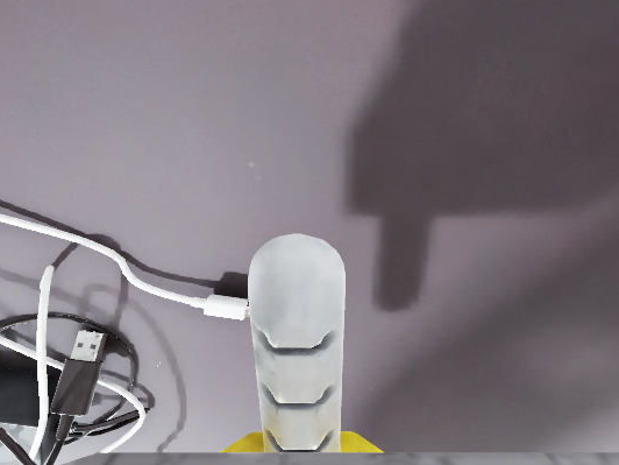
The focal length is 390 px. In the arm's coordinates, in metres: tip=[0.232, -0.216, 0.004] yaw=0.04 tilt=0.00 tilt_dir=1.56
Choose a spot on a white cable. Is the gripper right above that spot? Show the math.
White cable: at (237, 311)
Spot straight below the gripper: (309, 270)
Error right in the picture ≈ -0.030 m
Error up in the picture ≈ -0.011 m
Picture right, in the arm's axes = (cos(yaw), sin(yaw)) = (cos(0.04), sin(0.04)) = (0.999, 0.040)
Picture up, in the arm's axes = (-sin(yaw), cos(yaw)) = (-0.040, 0.999)
Move = error right × picture right + error up × picture up = -0.030 × (0.999, 0.040) + (-0.011) × (-0.040, 0.999) = (-0.030, -0.012) m
Target = tip + move = (0.232, -0.216) + (-0.030, -0.012) = (0.202, -0.228) m
Distance to move = √((-0.030)² + (-0.012)²) = 0.032 m
Lined up (within 0.02 m)? 0.032 ≥ 0.02, so no
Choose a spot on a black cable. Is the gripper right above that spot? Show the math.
Black cable: at (65, 401)
Spot straight below the gripper: (309, 270)
Error right in the picture ≈ -0.108 m
Error up in the picture ≈ -0.051 m
Picture right, in the arm's axes = (cos(yaw), sin(yaw)) = (cos(0.04), sin(0.04)) = (0.999, 0.040)
Picture up, in the arm's axes = (-sin(yaw), cos(yaw)) = (-0.040, 0.999)
Move = error right × picture right + error up × picture up = -0.108 × (0.999, 0.040) + (-0.051) × (-0.040, 0.999) = (-0.106, -0.055) m
Target = tip + move = (0.232, -0.216) + (-0.106, -0.055) = (0.126, -0.271) m
Distance to move = √((-0.106)² + (-0.055)²) = 0.119 m
Lined up (within 0.02 m)? 0.119 ≥ 0.02, so no
